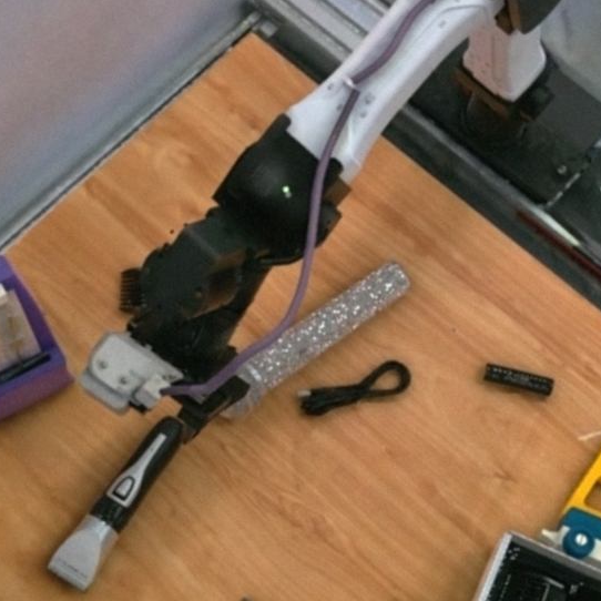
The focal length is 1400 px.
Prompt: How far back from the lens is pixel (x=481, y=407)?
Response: Its depth is about 1.36m.

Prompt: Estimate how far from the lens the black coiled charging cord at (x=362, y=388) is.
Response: Estimated at 1.35m.

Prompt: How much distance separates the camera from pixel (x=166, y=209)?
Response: Roughly 1.42m.

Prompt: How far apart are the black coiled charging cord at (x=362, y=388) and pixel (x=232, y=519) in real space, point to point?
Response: They're about 0.18m apart.

